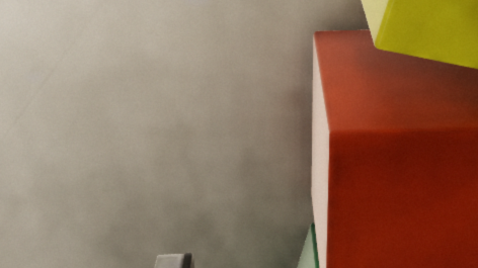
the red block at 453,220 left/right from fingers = Right 0.9 cm
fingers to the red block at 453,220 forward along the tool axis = 0.6 cm
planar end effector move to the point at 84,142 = Left 7.7 cm, up 0.7 cm
